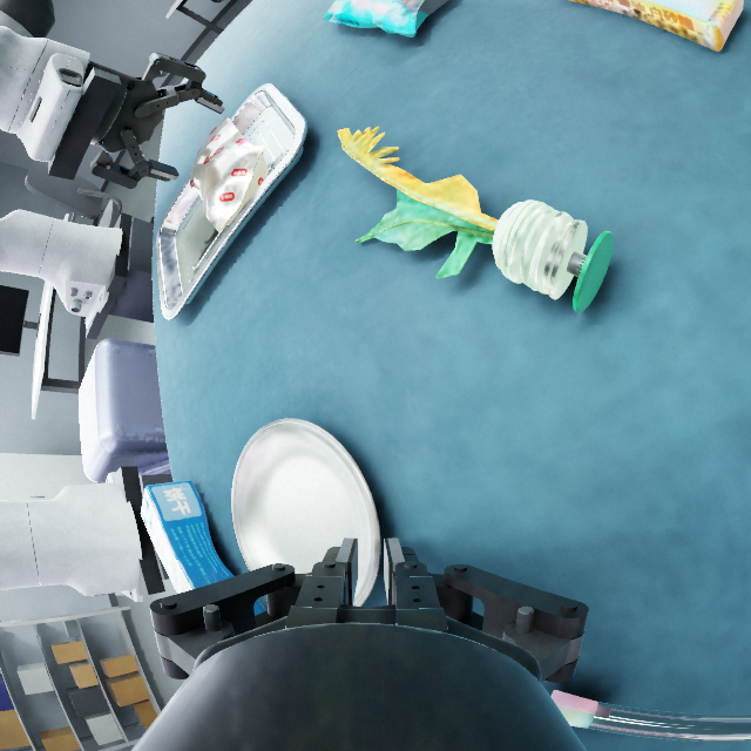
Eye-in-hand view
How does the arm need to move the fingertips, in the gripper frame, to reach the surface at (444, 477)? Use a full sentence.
Getting the fingertips onto the surface at (444, 477) requires moving 1.5 inches to the right, 1.6 inches up and 0.6 inches forward.
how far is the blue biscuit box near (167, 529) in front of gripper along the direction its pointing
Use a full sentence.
Along where the gripper points, the separation between its tips and the blue biscuit box near (167, 529) is 4.0 inches.
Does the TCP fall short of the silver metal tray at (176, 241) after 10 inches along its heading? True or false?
False
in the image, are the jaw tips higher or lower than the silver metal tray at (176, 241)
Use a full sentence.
The jaw tips are lower in the image.
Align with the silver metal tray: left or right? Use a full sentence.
To line up with the silver metal tray, the gripper must shift left.
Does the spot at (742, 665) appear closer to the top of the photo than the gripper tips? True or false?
False.
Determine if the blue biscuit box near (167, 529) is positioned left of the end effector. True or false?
True
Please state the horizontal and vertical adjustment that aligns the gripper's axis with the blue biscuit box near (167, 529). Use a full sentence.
The in-plane displacement from the gripper axis to the blue biscuit box near (167, 529) amounts to 6.7 inches to the left and 1.1 inches down.
